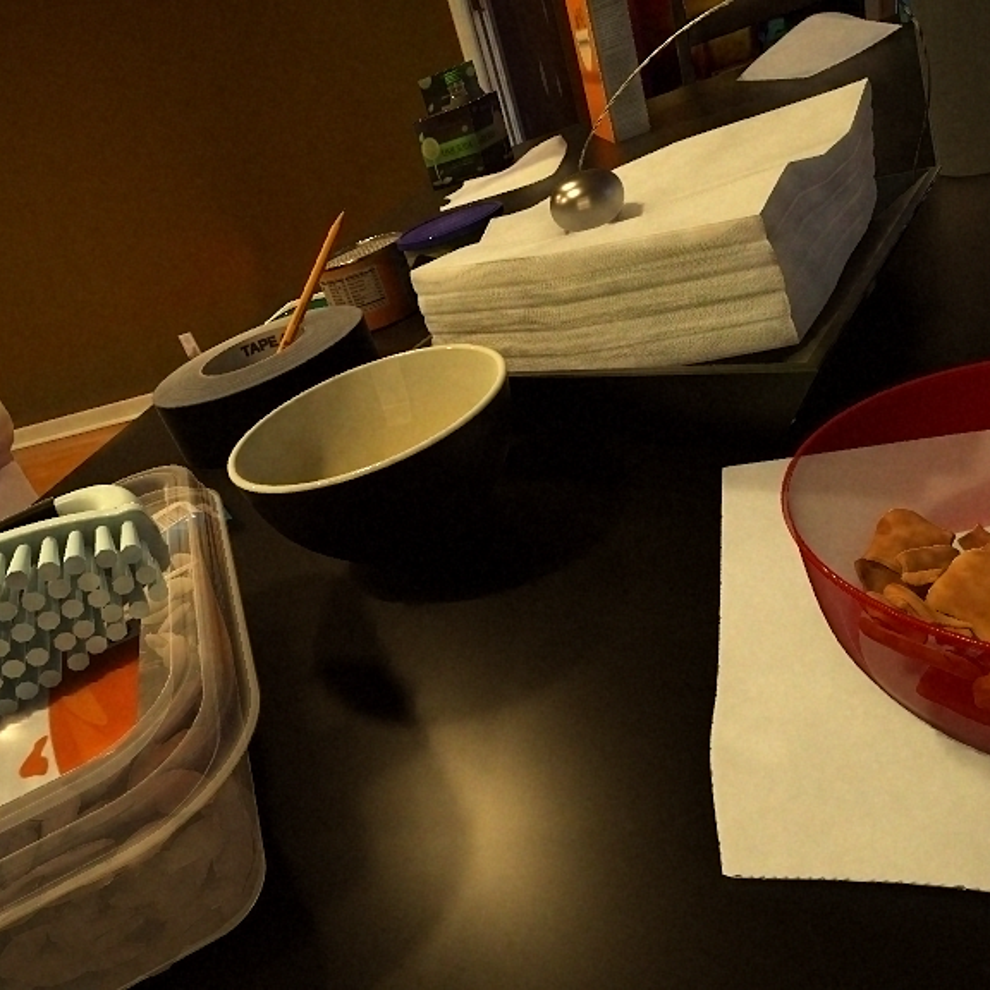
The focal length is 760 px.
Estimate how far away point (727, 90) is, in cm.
116.9
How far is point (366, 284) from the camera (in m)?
0.626
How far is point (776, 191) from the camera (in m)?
0.272
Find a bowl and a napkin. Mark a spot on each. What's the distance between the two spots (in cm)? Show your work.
Bowl: at (361, 449), depth ≈ 34.8 cm
Napkin: at (550, 150), depth ≈ 115.3 cm
Gap across the image ≈ 55.0 cm
Depth gap = 115.3 − 34.8 = 80.5 cm
Distance = √(gap across the image² + depth gap²) = √(55.0² + 80.5²) = 97.5 cm
